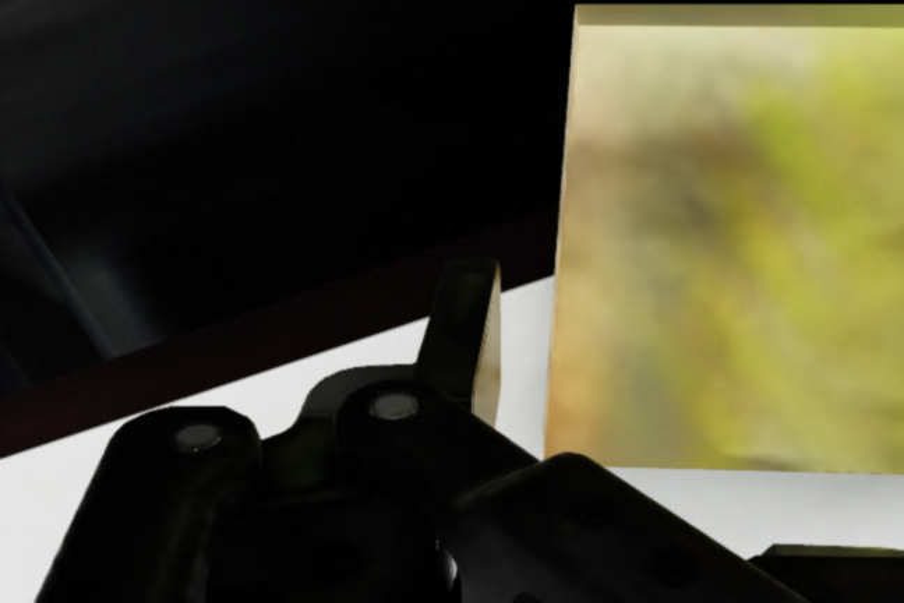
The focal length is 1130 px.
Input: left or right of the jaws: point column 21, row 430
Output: left
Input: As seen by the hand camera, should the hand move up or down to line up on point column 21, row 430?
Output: down
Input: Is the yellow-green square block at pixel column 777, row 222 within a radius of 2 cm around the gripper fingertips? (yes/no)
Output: no
